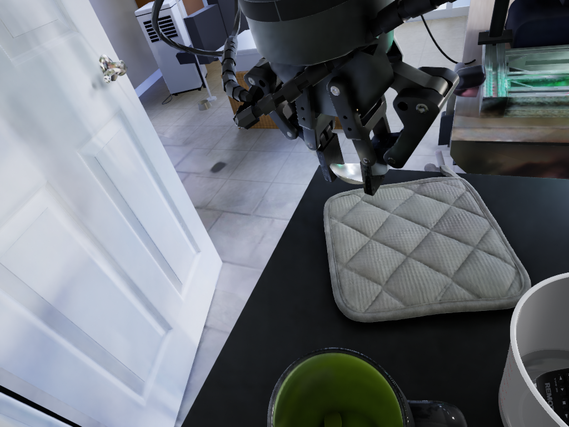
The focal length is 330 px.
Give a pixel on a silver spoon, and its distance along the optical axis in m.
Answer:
[344, 172], 0.276 m

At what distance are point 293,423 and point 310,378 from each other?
0.040 meters

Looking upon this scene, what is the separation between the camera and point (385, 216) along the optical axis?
445 mm

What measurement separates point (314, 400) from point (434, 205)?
288 millimetres

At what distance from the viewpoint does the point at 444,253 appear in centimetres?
38.0

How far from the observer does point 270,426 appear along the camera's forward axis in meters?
0.207

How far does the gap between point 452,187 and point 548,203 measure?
117 millimetres

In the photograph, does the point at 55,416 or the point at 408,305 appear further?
the point at 55,416

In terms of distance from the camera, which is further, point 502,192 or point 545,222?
point 502,192

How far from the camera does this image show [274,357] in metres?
0.353

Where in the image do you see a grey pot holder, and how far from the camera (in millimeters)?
[385, 252], 400 millimeters

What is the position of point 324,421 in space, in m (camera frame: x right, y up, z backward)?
(0.034, -0.178, -0.281)

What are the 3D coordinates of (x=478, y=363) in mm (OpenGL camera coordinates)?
(182, -140, -308)

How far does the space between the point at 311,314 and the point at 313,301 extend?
0.70 inches

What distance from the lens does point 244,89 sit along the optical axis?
0.632ft

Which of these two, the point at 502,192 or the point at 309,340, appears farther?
the point at 502,192

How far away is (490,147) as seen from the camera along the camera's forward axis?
2.116 feet

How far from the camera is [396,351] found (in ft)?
1.085

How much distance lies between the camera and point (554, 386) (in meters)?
0.256
